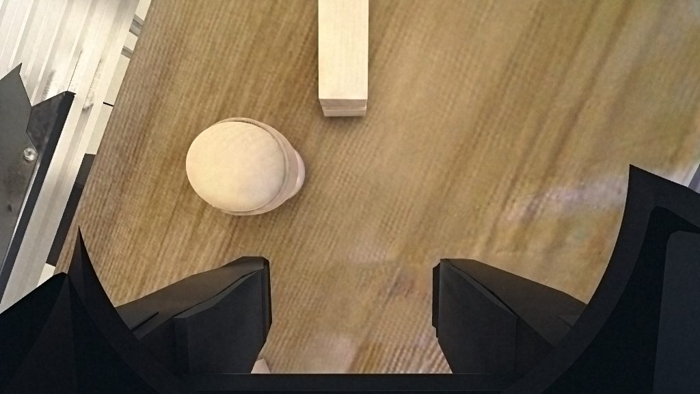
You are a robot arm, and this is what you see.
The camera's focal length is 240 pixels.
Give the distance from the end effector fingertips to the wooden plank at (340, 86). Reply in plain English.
Distance is 12 centimetres.
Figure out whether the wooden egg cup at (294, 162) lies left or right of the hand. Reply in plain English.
Left for the wooden egg cup at (294, 162).
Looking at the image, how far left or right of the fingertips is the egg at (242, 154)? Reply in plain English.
It comes to 4 centimetres left.
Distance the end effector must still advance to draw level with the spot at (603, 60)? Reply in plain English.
10 centimetres.
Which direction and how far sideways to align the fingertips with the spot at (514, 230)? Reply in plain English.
Looks like 12 centimetres right.
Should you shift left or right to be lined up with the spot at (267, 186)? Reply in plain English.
Going by the photo, left.
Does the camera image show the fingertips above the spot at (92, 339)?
Yes.
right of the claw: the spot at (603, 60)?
Yes
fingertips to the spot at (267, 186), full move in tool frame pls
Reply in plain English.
It's 4 centimetres left, 3 centimetres up and 3 centimetres forward in the gripper's frame.
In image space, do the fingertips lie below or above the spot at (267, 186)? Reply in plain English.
In the image, the fingertips are below the spot at (267, 186).
